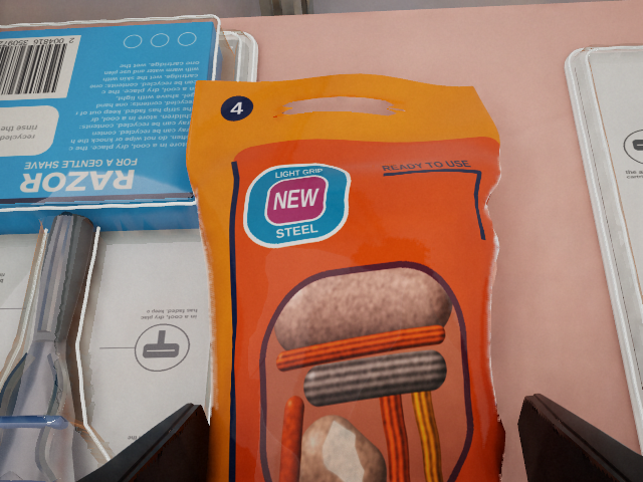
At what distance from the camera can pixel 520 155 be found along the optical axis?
22.4cm

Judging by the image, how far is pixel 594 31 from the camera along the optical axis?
0.813 ft

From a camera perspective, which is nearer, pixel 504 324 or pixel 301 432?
pixel 301 432

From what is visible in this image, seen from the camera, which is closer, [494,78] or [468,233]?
[468,233]

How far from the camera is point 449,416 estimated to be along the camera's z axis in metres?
0.129

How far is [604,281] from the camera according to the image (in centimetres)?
20.1

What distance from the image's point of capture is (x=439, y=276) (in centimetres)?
14.0

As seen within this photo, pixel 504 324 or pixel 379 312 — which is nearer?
pixel 379 312

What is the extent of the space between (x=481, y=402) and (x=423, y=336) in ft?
0.052

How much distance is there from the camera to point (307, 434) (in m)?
0.129

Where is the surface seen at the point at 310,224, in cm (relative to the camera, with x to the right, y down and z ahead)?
(-0.2, -0.3, 14.9)

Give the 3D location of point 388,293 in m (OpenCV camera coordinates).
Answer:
(0.013, 0.010, 0.138)

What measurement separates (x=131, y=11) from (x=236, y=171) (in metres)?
0.245

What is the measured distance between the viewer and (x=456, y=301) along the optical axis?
0.452 feet

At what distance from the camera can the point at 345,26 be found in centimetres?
25.7

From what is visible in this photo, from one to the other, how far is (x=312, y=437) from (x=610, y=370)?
98mm

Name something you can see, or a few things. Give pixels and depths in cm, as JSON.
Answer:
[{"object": "orange razor bag", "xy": [307, 215], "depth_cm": 15.2}]

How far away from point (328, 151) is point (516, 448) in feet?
0.290
